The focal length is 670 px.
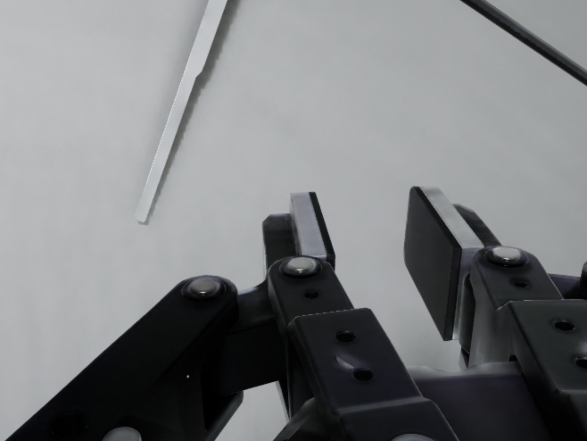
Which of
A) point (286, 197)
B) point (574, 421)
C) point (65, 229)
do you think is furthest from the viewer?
point (286, 197)

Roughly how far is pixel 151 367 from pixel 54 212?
15.5 centimetres

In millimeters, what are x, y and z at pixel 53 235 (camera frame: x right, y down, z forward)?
(-86, 5, 235)

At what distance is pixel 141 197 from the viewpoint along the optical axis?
244 millimetres

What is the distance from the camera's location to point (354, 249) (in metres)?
0.274

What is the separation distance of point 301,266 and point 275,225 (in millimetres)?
35

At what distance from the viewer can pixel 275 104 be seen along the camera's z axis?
270 mm

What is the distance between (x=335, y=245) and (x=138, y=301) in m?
0.082

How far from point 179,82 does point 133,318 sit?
0.300 ft

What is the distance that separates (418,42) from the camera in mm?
297

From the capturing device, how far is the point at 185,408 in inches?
4.06

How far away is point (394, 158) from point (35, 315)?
15.6 centimetres

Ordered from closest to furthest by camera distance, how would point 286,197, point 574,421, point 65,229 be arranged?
point 574,421 → point 65,229 → point 286,197

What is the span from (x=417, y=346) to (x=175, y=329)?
18.9 centimetres

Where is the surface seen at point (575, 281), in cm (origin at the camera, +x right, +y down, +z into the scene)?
(5.3, 1.2, 12.9)

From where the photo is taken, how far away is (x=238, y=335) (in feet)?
0.379

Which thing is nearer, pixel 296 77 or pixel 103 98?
pixel 103 98

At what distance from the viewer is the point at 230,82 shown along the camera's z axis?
26.5cm

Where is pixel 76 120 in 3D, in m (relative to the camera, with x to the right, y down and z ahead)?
(-0.079, -0.037, 0.243)

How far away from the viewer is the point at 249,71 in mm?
268

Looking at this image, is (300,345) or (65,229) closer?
(300,345)

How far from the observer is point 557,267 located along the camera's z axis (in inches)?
12.06

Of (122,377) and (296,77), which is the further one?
(296,77)
